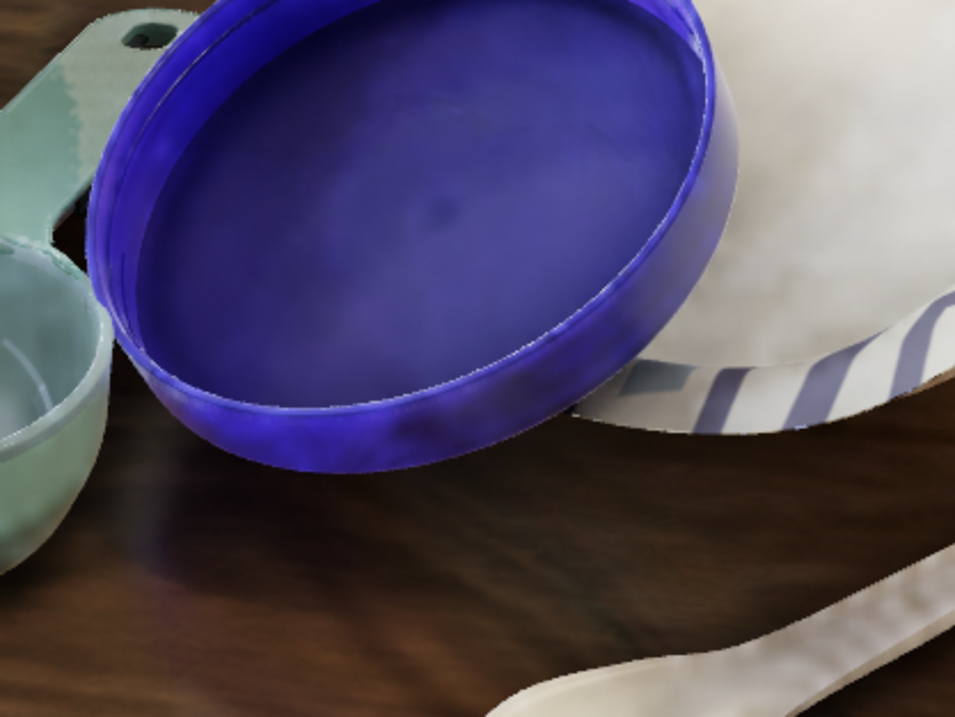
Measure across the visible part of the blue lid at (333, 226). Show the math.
Physical size ≈ 9.5 cm
Endpoints: (114, 331), (712, 47)
Apparent size = √((712 - 114)² + (331 - 47)²) = 662 px
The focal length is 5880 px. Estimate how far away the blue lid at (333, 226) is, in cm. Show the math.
Distance = focal length × physical size / apparent size = 5880 × 9.5 / 662 = 84.4 cm
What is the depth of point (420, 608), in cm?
83.0
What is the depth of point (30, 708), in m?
0.816
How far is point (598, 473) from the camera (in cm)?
85.0
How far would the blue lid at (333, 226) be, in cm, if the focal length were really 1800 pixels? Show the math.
Distance = focal length × physical size / apparent size = 1800 × 9.5 / 662 = 25.8 cm
